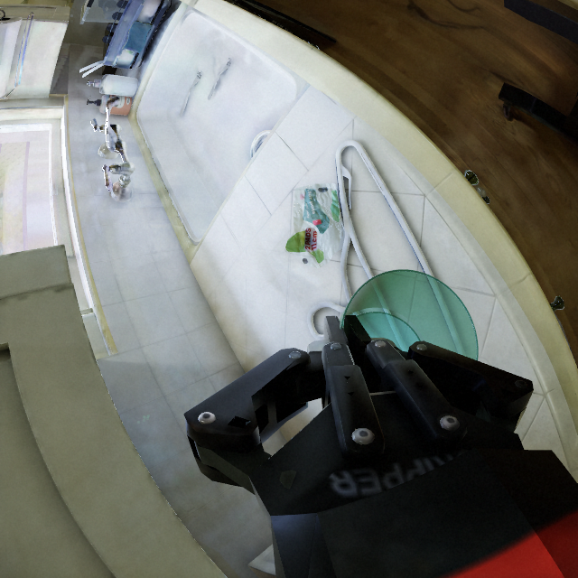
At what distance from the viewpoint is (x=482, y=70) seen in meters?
0.774

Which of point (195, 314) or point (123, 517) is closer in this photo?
point (123, 517)

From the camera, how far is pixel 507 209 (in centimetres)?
88.3

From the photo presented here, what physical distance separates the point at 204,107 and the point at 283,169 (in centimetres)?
63.8

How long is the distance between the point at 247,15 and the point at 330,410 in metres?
0.718

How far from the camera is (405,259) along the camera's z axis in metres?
0.357

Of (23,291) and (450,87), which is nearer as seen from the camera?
(23,291)

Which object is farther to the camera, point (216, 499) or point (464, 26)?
point (464, 26)

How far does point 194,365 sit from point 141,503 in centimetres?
42.5

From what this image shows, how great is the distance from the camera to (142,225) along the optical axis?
67.5cm

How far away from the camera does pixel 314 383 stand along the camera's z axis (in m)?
0.115

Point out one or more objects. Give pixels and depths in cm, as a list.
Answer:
- crumpled plastic bag (312, 236): 41.5 cm
- tap spout (112, 141): 60.0 cm
- white plastic hanger (377, 176): 35.4 cm

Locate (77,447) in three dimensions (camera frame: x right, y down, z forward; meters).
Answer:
(-0.150, 0.113, 0.145)

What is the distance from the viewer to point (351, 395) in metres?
0.084

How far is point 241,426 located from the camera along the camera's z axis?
8.0cm

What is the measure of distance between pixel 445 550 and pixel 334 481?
0.039 meters

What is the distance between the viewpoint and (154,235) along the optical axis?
684 millimetres

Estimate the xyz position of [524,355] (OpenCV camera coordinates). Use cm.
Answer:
(29.0, 8.2, 26.8)
